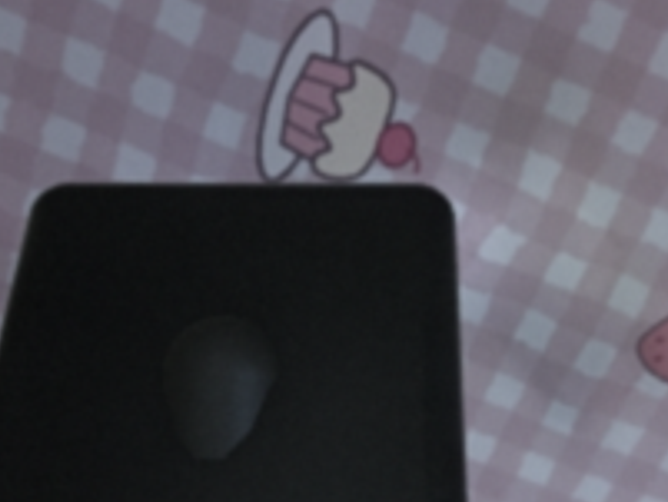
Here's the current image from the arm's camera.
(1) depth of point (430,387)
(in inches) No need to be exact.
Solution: 2
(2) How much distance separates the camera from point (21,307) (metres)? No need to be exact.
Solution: 0.07
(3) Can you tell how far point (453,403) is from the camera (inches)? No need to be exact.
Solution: 2
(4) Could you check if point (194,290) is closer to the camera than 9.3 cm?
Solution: Yes.
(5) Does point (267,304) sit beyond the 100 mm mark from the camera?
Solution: No.
